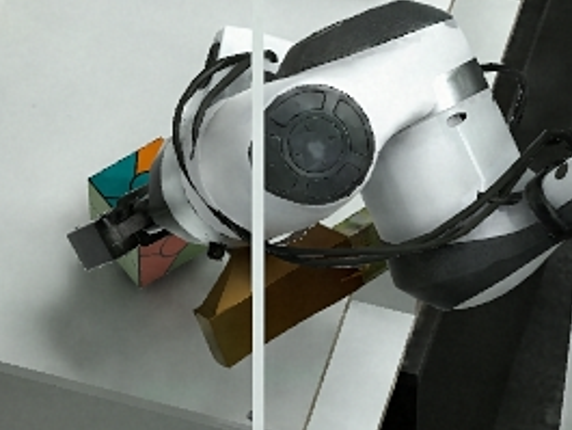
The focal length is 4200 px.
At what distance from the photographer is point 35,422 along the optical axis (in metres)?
2.728

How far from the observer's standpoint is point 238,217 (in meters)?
2.429

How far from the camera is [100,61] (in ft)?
9.208

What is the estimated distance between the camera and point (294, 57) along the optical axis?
8.016ft

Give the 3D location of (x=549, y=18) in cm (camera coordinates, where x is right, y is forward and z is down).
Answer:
(20.5, 327.1, -15.3)

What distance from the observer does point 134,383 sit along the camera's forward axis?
2.663 meters

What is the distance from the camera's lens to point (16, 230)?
2729 mm

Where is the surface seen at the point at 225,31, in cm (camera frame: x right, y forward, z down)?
(-3.6, 252.5, -11.0)

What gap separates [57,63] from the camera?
2.805m

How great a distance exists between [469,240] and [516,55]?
31.07 inches

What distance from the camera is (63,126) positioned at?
2.776 metres

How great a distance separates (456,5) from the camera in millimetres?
3209

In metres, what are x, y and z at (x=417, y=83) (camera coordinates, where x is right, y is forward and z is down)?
(0.076, 2.420, -0.076)
